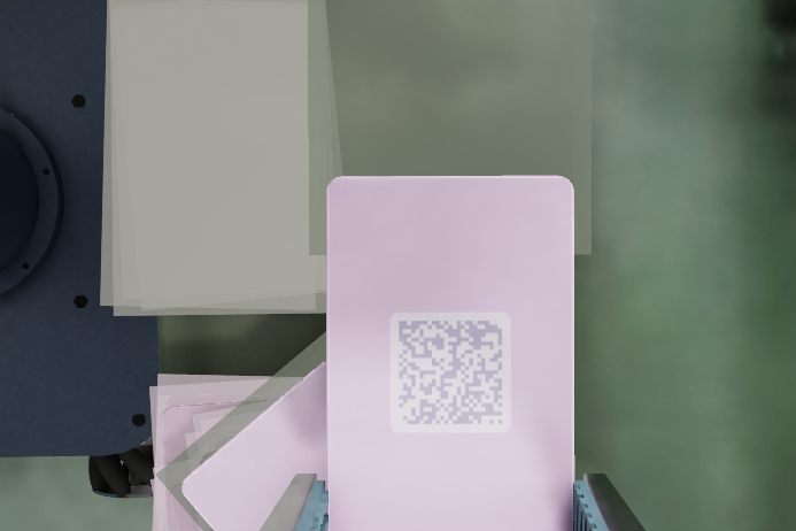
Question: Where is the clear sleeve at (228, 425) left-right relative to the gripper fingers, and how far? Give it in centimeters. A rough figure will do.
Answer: 6 centimeters to the left.

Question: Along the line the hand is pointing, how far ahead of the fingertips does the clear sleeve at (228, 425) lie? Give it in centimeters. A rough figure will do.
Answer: Roughly 3 centimeters.

